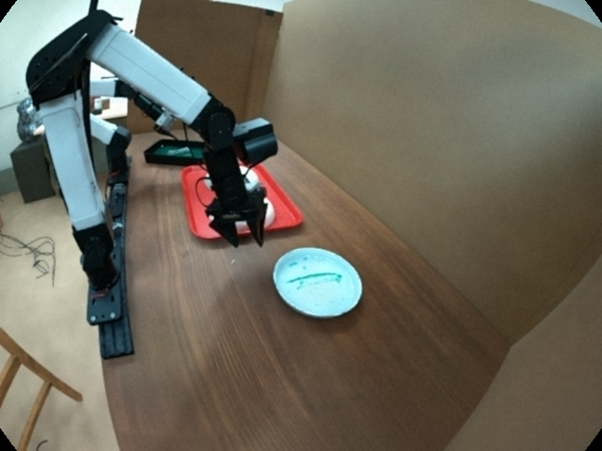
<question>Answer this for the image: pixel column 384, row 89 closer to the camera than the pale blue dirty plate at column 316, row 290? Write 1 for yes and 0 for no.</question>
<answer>0</answer>
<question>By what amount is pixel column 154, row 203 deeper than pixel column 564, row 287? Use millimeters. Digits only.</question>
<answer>318</answer>
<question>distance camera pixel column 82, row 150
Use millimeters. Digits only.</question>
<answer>231</answer>
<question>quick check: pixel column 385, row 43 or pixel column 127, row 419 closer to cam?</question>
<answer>pixel column 127, row 419</answer>
